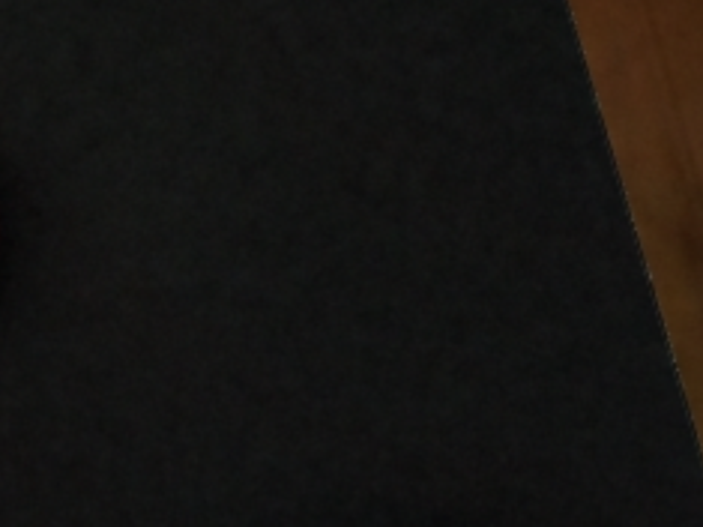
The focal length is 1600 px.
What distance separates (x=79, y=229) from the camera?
0.369 meters

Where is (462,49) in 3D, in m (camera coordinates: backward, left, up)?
(-0.367, -0.025, 0.049)

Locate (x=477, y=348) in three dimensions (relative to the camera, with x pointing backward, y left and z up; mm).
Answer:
(-355, -27, -18)

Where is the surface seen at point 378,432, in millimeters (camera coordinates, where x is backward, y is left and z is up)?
(-354, -5, -37)

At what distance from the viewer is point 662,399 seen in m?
0.349

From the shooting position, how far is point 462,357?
0.355m

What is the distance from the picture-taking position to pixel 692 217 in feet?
2.709

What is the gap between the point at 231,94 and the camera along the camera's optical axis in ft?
1.216

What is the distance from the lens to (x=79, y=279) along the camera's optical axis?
36.7cm

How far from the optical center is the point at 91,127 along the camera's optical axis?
1.223ft

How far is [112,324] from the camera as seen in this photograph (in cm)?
36.4

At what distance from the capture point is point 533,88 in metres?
0.364
